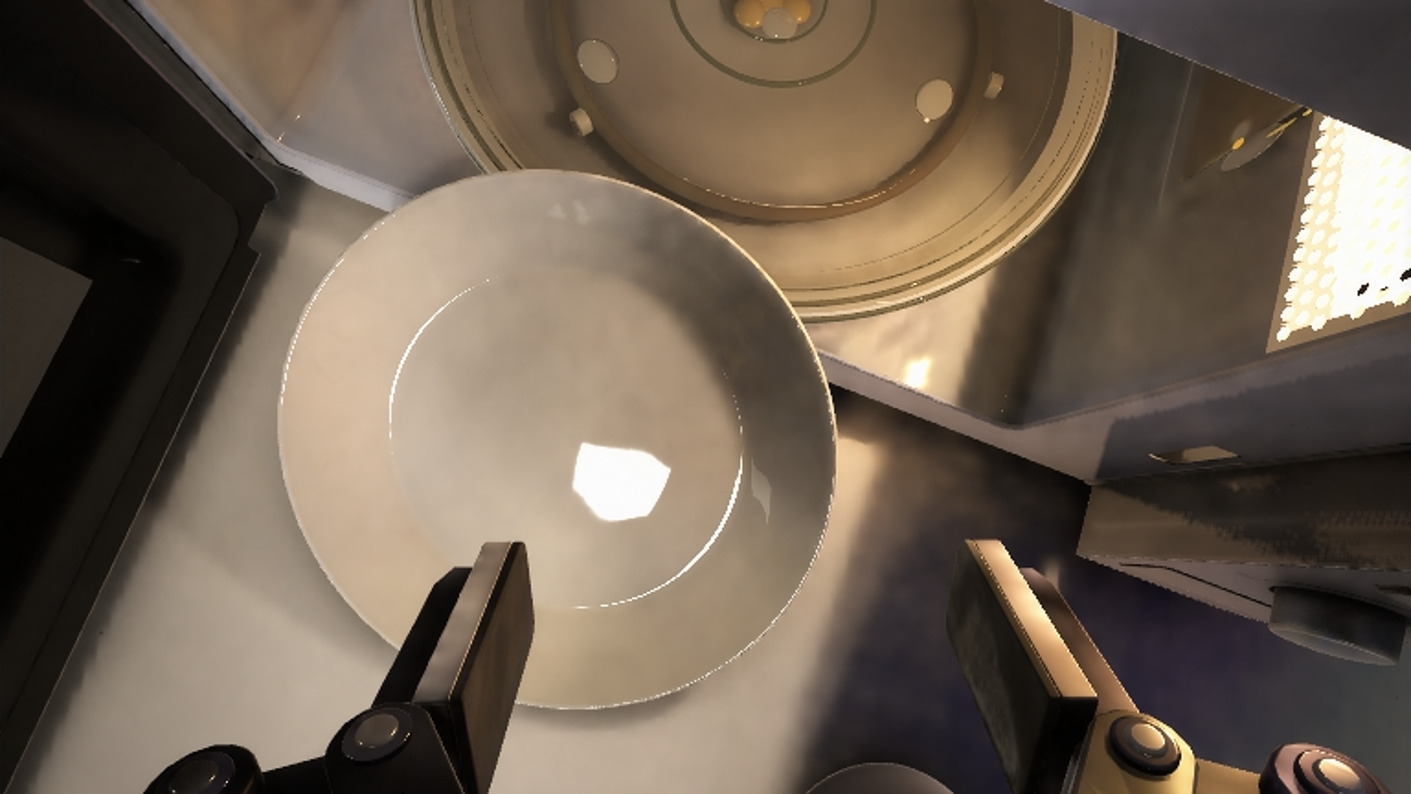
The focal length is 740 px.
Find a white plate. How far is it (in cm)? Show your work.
Position in the image: (662, 464)
Edges: (299, 319), (819, 551)
Size in pixels = sqrt((819 - 299)^2 + (551 - 319)^2) = 569 px
True size ≈ 18.9 cm
Depth = focal length * true size / size in pixels = 740 * 18.9 / 569 = 24.6 cm
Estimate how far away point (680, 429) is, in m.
0.26
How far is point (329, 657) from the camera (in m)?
0.27
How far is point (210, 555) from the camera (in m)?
0.28
